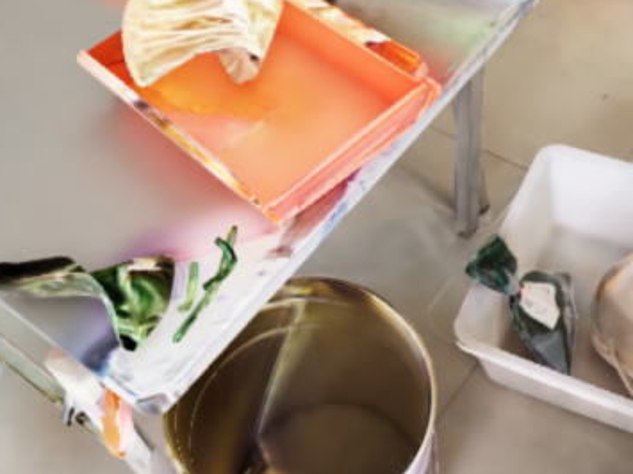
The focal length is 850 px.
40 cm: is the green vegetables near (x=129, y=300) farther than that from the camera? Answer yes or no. yes
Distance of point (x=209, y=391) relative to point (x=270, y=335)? 10.4 cm
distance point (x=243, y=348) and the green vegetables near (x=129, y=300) 37.9 cm
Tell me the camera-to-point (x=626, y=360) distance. 116.6 cm
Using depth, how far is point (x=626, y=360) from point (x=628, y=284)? 10.6 cm
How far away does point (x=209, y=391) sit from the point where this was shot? 106.6 cm
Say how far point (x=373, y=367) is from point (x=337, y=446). 16.1 cm
